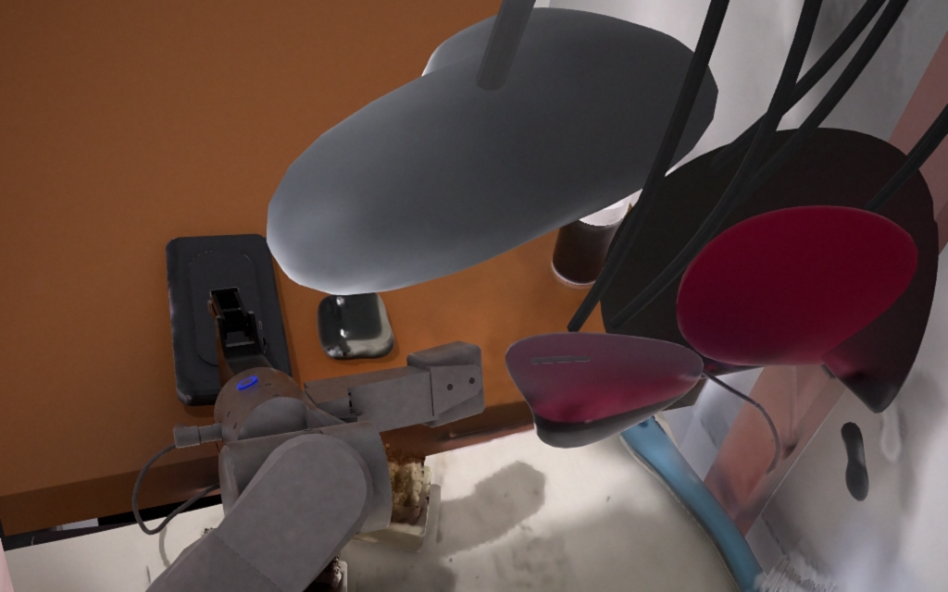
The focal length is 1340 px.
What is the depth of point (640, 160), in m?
0.705
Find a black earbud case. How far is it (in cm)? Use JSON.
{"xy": [349, 317], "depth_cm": 103.2}
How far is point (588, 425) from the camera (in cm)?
75.3
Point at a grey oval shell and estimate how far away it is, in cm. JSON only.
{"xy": [552, 111], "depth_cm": 67.3}
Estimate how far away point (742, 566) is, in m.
0.962
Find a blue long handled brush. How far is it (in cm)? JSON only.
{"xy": [698, 506], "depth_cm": 99.2}
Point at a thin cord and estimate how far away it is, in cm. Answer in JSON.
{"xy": [727, 387], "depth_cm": 80.5}
